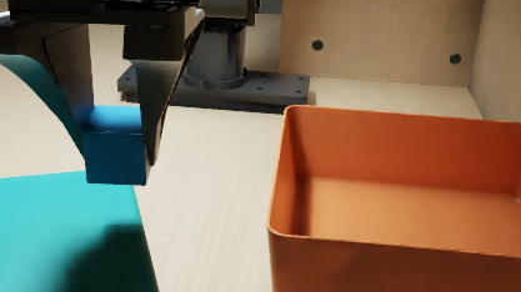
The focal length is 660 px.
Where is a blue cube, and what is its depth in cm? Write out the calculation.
Position in the image: (118, 154)
Edge pixels: (116, 106), (116, 184)
Size in pixels = 184 - 106 = 78 px
Real size ≈ 4.0 cm
Distance from the camera = focal length × real size / size in pixels = 660 × 4.0 / 78 = 33.8 cm
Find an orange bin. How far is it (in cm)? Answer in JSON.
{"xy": [410, 252], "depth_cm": 33.9}
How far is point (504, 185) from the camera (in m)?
0.51
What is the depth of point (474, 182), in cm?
51.1
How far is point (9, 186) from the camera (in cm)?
38.6
